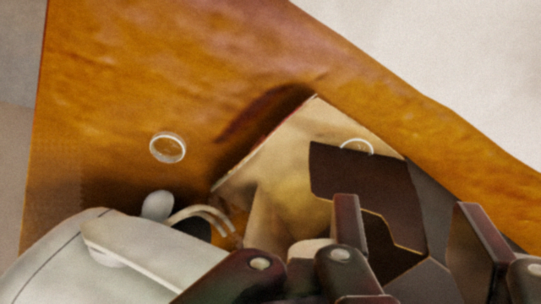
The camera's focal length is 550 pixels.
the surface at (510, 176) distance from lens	27.5 cm
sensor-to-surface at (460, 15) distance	22.3 cm
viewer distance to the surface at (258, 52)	24.0 cm
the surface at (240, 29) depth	23.4 cm
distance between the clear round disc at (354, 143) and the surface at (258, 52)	6.4 cm
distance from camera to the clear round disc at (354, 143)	26.0 cm
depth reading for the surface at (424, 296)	23.1 cm
